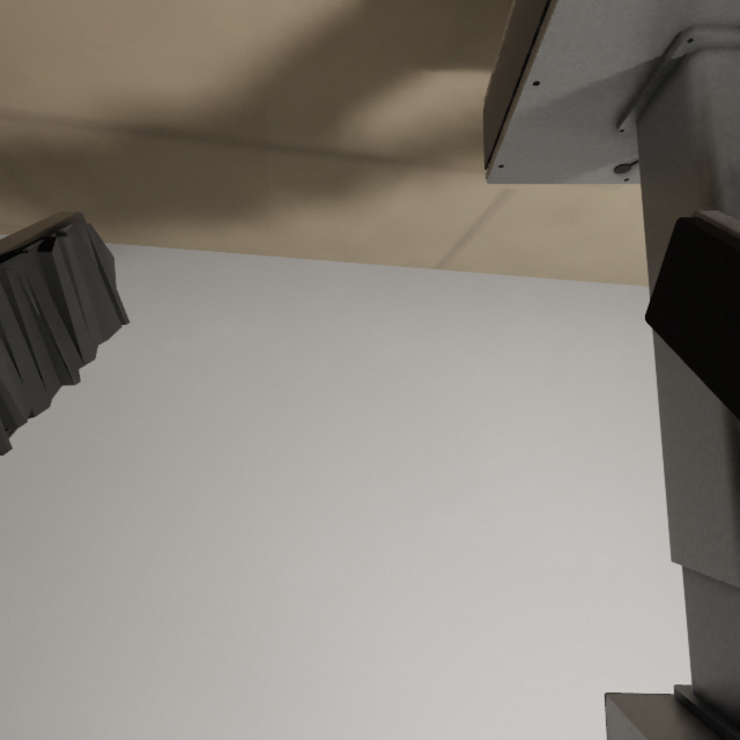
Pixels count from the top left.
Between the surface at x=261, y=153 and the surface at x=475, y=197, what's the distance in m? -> Approx. 0.77 m
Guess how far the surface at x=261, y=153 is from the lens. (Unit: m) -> Approx. 1.57 m
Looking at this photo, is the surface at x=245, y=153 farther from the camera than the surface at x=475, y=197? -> No
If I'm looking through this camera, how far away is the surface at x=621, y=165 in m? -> Approx. 0.87 m
